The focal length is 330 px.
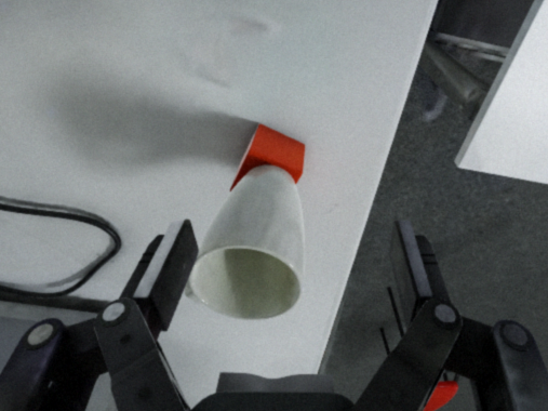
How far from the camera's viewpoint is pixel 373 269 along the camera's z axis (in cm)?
173.9

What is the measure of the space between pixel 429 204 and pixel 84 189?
137.9 cm

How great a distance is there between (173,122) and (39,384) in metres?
0.256

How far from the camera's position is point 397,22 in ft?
0.768

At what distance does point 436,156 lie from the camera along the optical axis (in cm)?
126.1

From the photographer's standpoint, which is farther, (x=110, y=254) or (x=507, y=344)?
(x=110, y=254)

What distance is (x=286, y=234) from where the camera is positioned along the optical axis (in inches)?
8.29

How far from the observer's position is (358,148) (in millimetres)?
311

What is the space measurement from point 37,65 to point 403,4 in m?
0.313

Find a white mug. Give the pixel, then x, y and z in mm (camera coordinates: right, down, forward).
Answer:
(240, 286), at (-18, 54, 255)

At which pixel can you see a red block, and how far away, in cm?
[278, 153], 28.5 cm

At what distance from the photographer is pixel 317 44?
0.839ft

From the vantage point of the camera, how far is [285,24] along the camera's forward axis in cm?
25.0

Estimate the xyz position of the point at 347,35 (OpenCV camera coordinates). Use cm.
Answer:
(6.3, -13.9, 24.7)

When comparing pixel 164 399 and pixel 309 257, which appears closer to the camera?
pixel 164 399

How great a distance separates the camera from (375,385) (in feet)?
0.281

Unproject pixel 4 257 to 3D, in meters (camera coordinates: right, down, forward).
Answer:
(-0.330, 0.058, 0.490)

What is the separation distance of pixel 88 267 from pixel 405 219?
4.368 ft

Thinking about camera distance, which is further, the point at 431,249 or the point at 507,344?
the point at 431,249
